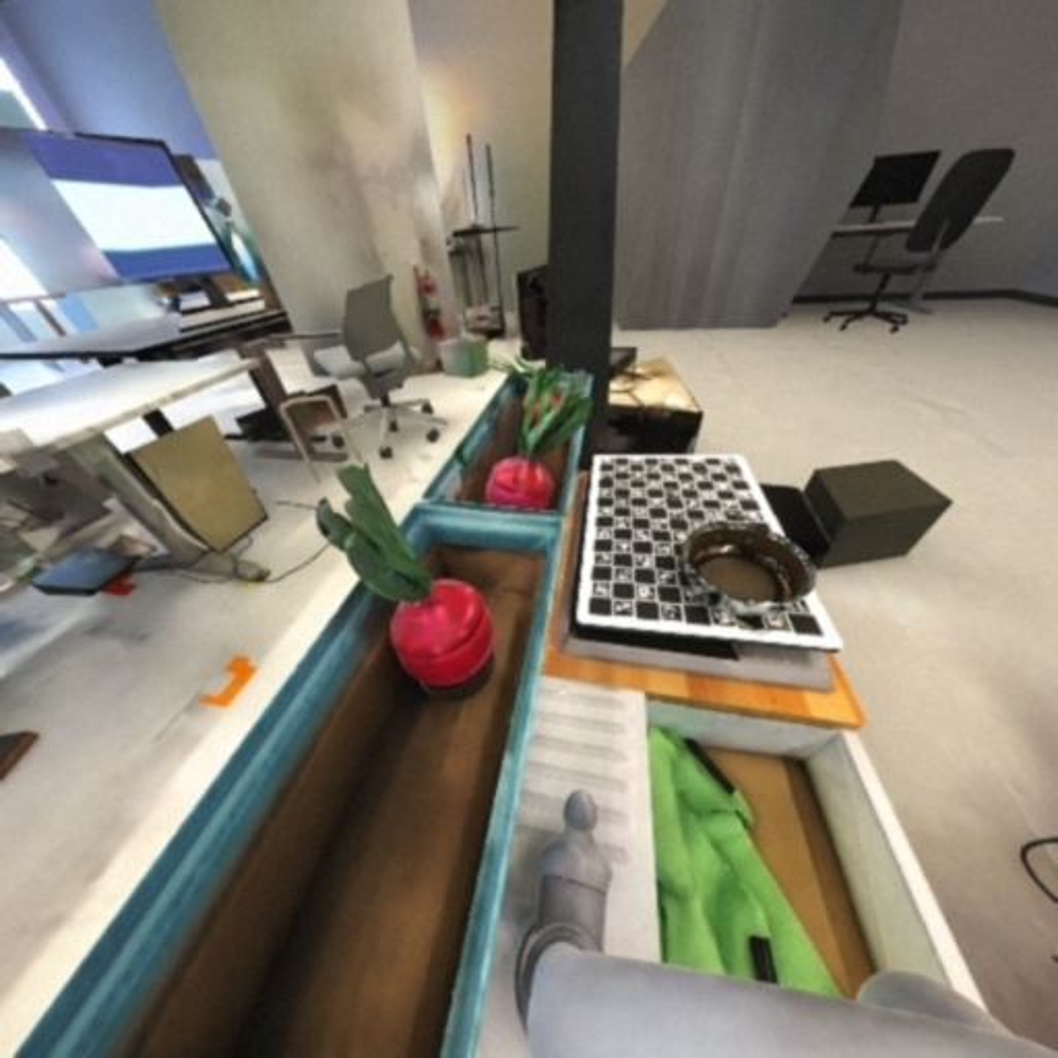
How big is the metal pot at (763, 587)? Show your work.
Real span ≈ 9.9 cm
Edge pixels: (694, 530), (793, 604)
Span in pixels = √((793 - 694)² + (604 - 530)²) = 124 px
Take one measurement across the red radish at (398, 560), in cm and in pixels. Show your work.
Real span ≈ 11.1 cm
Edge pixels: (340, 465), (469, 675)
Span in pixels = √((469 - 340)² + (675 - 465)²) = 246 px
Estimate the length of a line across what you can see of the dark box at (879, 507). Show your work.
Real span ≈ 30.6 cm
Edge pixels: (872, 463), (888, 557)
Span in pixels = √((888 - 872)² + (557 - 463)²) = 95 px
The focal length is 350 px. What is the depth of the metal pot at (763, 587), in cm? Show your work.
Depth = focal length × real span / span in pixels = 350 × 9.9 / 124 = 27.9 cm
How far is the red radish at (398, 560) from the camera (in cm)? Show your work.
Depth = focal length × real span / span in pixels = 350 × 11.1 / 246 = 15.8 cm
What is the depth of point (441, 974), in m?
0.120
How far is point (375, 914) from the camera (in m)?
0.132
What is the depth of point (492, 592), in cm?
24.7
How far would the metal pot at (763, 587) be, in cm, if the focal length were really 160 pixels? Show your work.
Depth = focal length × real span / span in pixels = 160 × 9.9 / 124 = 12.8 cm
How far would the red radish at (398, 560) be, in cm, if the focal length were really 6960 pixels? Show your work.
Depth = focal length × real span / span in pixels = 6960 × 11.1 / 246 = 314.0 cm
